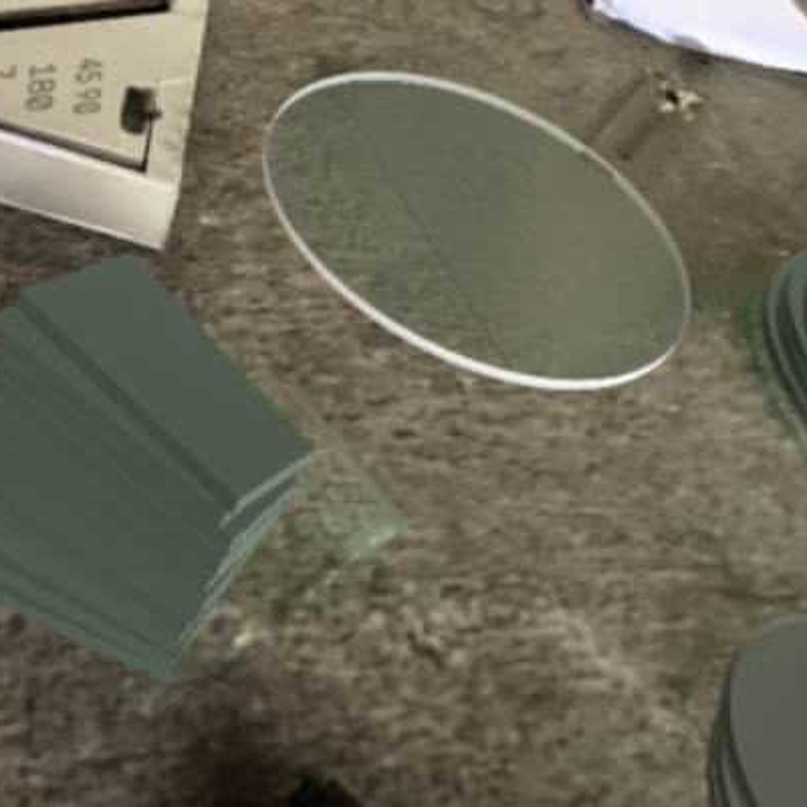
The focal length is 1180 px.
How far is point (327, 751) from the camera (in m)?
0.273
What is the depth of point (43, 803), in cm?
24.3
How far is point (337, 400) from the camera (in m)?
0.353
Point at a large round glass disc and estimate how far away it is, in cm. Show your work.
Pixel: (473, 228)
Endpoints: (270, 127), (681, 333)
Apparent span = sqrt((681 - 270)^2 + (333 - 127)^2) = 460 px
Actual span: about 16.7 cm
Depth = focal length * actual span / apparent span = 1180 * 16.7 / 460 = 42.8 cm
